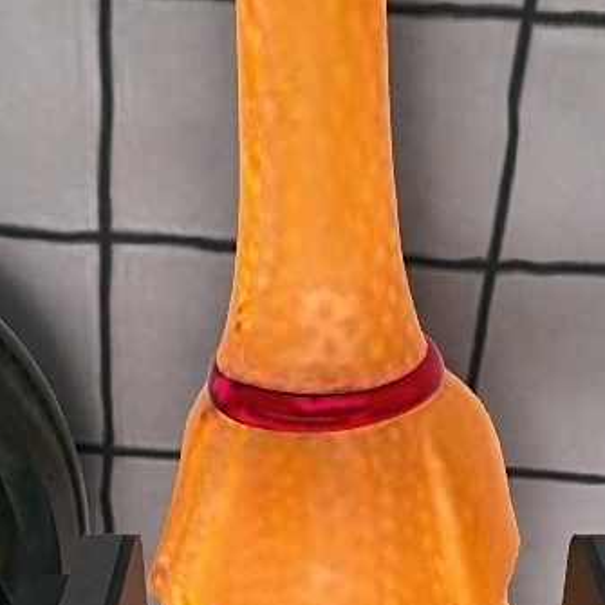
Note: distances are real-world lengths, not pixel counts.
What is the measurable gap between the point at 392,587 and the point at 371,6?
0.097m

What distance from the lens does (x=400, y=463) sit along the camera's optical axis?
212 millimetres

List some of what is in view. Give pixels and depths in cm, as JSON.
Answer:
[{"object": "orange rubber chicken", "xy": [338, 493], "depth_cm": 20.8}]

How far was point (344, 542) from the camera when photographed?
0.208m

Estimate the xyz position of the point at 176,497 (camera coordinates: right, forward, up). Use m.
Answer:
(-0.023, 0.225, -0.036)

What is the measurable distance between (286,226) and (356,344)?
0.023 meters

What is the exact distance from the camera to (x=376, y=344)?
0.682 feet

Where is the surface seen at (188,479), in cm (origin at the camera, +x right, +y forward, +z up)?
(-2.1, 22.2, -3.2)

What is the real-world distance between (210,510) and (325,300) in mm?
43

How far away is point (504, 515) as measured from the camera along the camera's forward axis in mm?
230

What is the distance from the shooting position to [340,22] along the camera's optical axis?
19.1 centimetres

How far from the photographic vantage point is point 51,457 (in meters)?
0.237

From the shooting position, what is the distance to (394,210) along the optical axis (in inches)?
8.26

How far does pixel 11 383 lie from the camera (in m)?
0.230
